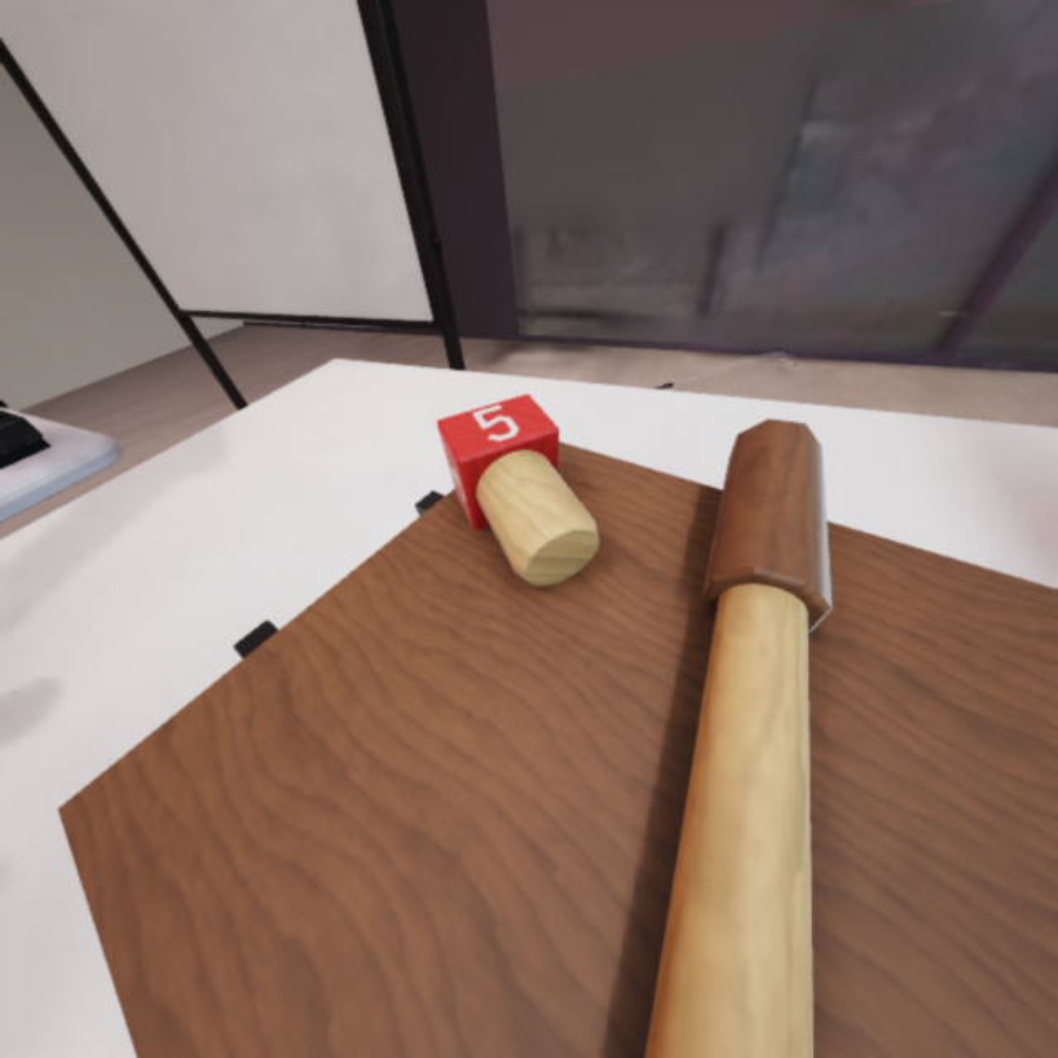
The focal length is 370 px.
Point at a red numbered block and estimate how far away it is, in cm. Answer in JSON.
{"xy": [539, 518], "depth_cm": 8.7}
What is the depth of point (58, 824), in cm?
14.1
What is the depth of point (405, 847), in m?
0.07
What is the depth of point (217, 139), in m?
0.70
